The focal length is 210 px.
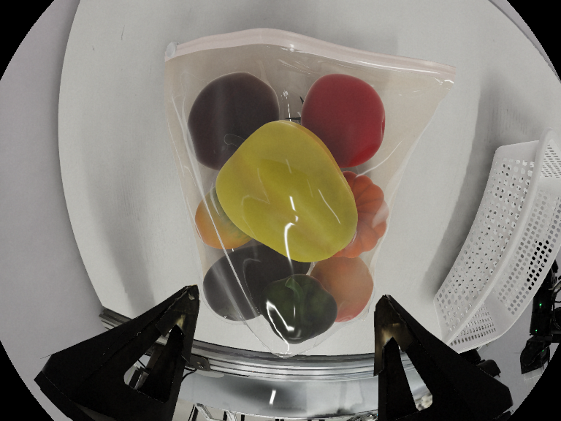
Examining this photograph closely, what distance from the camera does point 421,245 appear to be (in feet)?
0.82

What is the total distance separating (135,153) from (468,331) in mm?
587

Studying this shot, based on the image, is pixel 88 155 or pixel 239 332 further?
pixel 239 332

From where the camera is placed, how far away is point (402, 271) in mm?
266

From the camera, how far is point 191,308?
9.1cm

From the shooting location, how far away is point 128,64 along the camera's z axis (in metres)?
0.17

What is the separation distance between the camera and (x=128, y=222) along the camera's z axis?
0.25 m

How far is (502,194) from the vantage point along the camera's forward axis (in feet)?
0.54

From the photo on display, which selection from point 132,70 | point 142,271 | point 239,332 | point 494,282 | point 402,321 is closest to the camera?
point 402,321

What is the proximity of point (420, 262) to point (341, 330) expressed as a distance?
174 mm

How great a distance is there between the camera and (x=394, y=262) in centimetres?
26.0

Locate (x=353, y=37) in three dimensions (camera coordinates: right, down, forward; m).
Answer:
(0.076, -0.181, 0.162)

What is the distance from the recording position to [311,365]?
349mm

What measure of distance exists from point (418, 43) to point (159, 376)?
35.8cm

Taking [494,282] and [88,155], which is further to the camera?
[88,155]

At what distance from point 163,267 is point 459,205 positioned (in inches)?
17.23

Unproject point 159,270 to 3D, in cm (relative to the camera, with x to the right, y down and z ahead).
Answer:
(-18.4, 9.1, 28.0)

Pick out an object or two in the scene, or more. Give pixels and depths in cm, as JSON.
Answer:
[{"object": "white plastic basket", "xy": [517, 165], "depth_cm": 13.5}, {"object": "clear zip top bag", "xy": [288, 158], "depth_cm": 9.6}]
